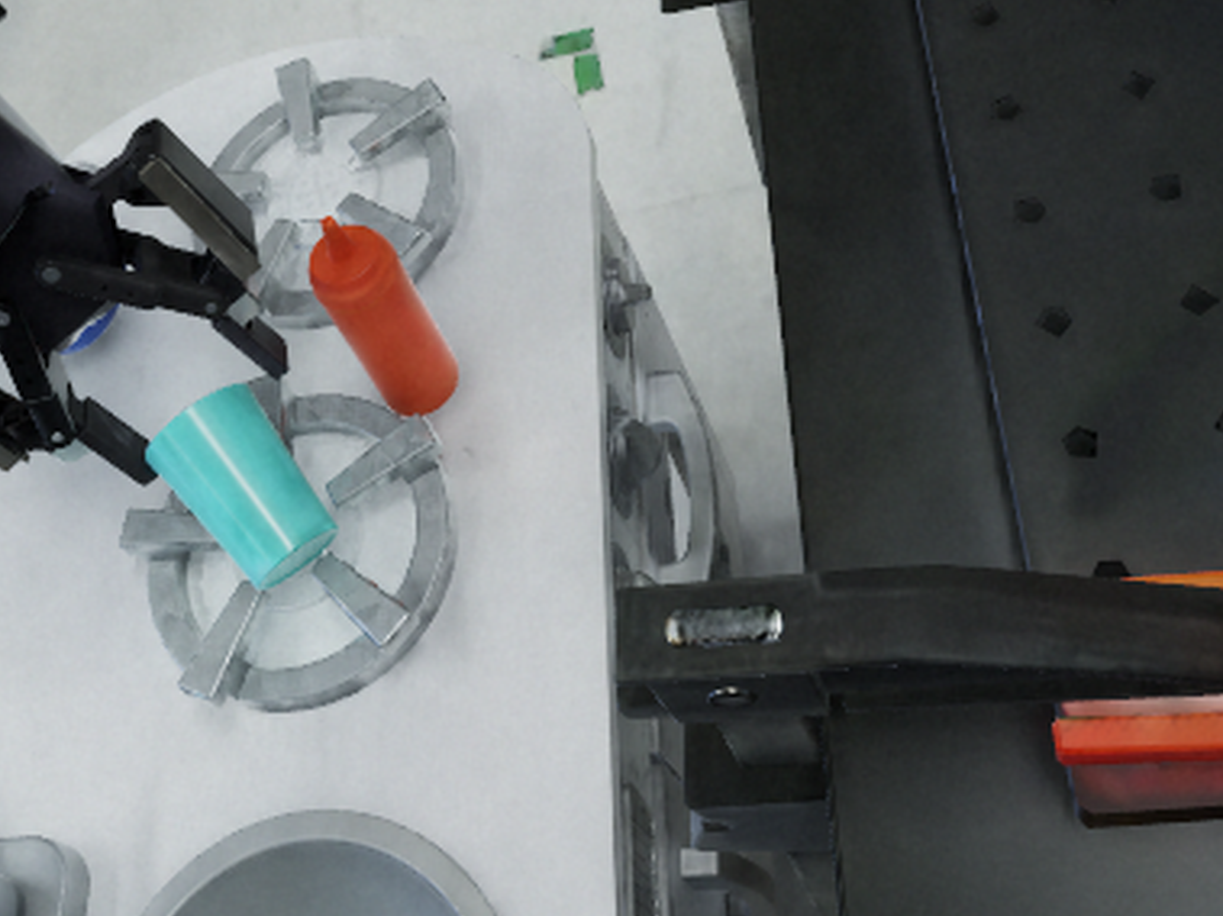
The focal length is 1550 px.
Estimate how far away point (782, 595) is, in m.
0.245
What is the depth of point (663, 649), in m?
0.247
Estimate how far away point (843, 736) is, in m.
0.277
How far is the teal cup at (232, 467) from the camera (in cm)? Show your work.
Actual span ~ 7.6 cm
Endpoints: (186, 409), (309, 562)
Apparent span = sqrt((309 - 186)**2 + (562 - 409)**2) = 196 px
Distance from the camera = focal length * actual span / apparent span = 1550 * 7.6 / 196 = 60.1 cm
